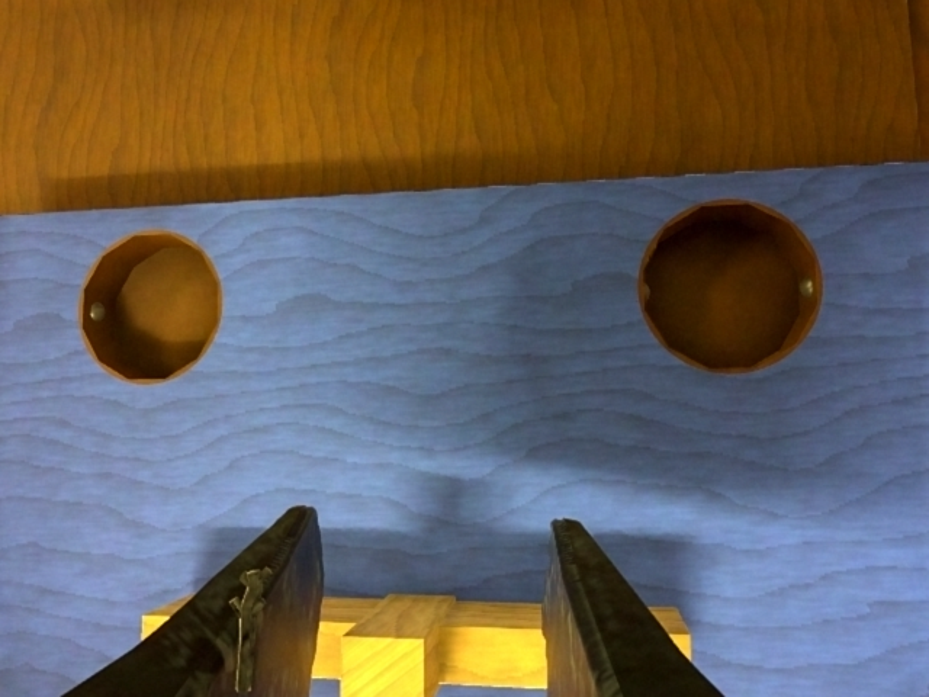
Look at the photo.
1. To aim at point 576,185, where should the TCP go, across and up or down?
A. left 1 in / up 1 in B. right 1 in / up 1 in C. right 1 in / down 1 in D. left 1 in / down 1 in
B
2. Distance of point 576,185 from the lens?
A. 4 in B. 6 in C. 2 in D. 3 in
B
3. Does the direction the gripper faces take it within 1 in of point 591,151?
A. Yes B. No
B
